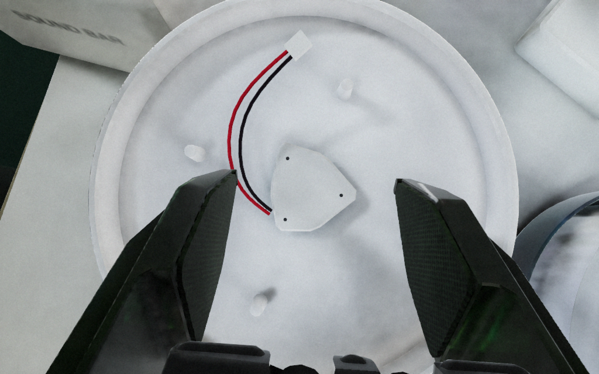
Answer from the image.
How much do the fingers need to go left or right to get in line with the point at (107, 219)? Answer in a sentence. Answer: The left-right offset of the point at (107, 219) with respect to the end effector is 8.5 cm to the left.
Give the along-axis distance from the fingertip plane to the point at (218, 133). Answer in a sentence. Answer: In the gripper's forward direction, the gap from the tips to the point at (218, 133) measures 4.0 cm.
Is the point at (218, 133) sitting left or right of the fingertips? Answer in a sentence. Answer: Relative to the end effector, the point at (218, 133) falls on the left.
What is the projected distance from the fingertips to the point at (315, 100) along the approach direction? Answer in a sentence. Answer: Along where the gripper points, the separation between its tips and the point at (315, 100) is 5.0 cm.
